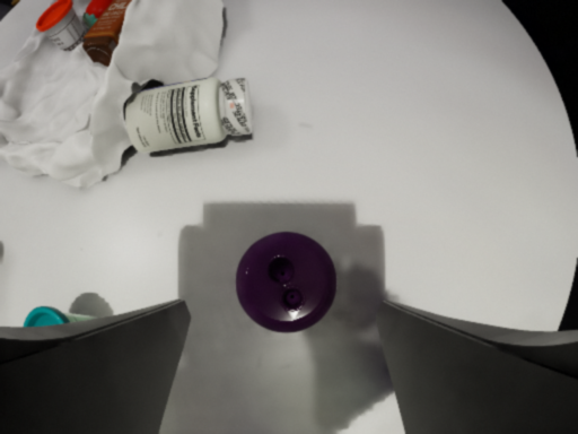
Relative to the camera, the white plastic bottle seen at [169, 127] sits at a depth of 17 centimeters.
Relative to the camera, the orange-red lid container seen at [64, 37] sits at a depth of 23 centimeters.
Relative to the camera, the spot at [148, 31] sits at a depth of 17 centimeters.
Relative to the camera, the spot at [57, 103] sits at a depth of 22 centimeters.
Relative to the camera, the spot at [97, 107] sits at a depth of 15 centimeters.
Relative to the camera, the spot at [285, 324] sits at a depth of 12 centimeters.
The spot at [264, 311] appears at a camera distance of 12 centimeters.
